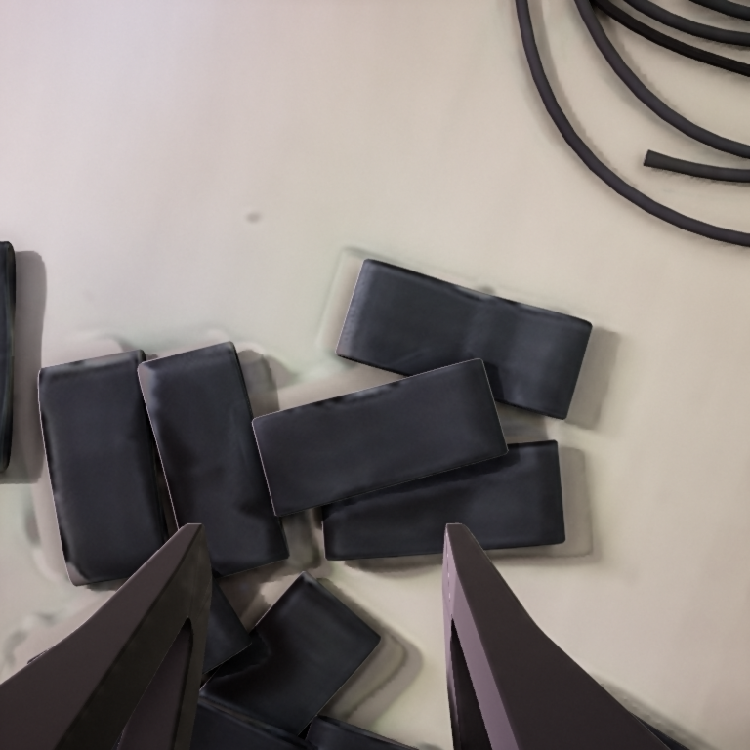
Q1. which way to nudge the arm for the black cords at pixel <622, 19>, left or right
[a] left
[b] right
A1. b

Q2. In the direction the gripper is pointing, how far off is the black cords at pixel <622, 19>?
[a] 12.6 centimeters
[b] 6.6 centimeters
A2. a

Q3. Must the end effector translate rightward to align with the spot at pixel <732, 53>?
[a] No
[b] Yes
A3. b

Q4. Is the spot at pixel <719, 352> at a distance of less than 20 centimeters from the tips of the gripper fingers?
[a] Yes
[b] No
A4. a

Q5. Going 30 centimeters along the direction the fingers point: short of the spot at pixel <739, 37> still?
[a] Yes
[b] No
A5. b

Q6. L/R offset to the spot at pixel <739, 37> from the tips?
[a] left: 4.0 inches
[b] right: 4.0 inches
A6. b

